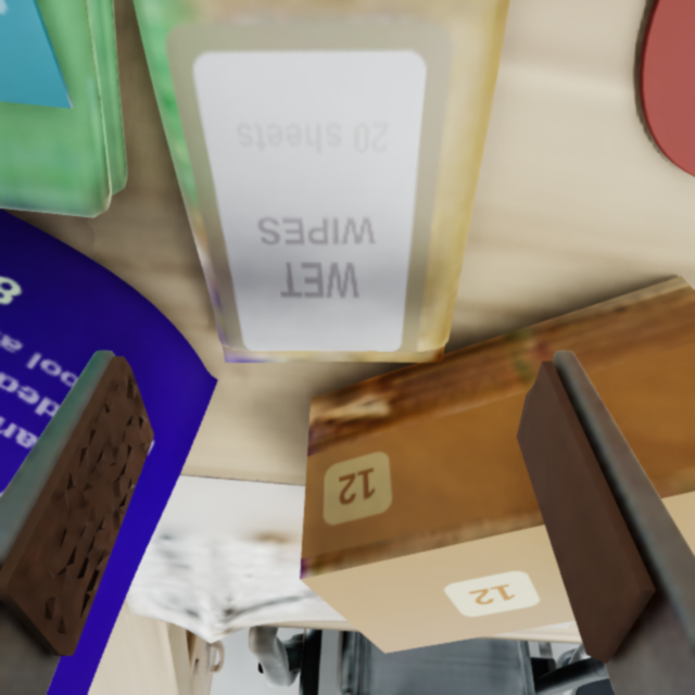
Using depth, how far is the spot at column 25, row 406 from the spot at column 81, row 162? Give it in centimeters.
7.0 cm

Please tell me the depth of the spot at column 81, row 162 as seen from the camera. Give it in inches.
4.9 in

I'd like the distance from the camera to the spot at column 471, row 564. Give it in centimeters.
15.6 cm

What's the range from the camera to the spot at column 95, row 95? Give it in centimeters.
11.9 cm

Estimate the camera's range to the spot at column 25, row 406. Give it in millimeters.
144 mm

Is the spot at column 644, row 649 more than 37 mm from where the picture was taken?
yep

